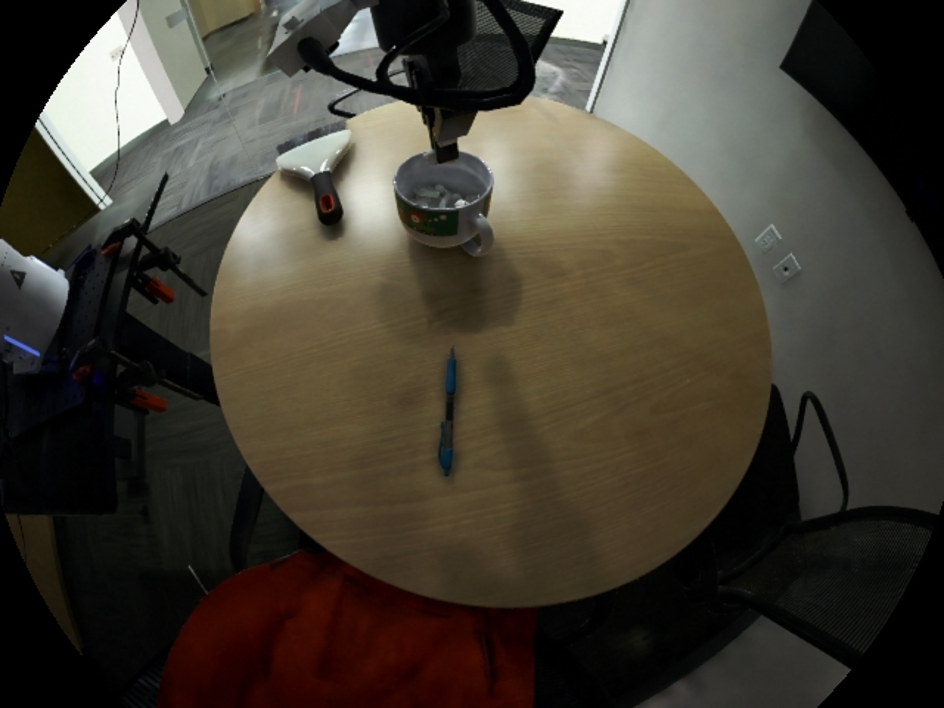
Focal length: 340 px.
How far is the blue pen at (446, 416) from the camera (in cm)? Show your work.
True span ≈ 13.8 cm
Edge pixels: (444, 476), (450, 346)
Span in pixels = √((450 − 444)² + (476 − 346)²) = 130 px
Depth = focal length × true span / span in pixels = 340 × 13.8 / 130 = 36.1 cm
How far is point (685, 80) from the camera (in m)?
0.951
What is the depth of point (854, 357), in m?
0.630
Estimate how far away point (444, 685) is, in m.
0.213
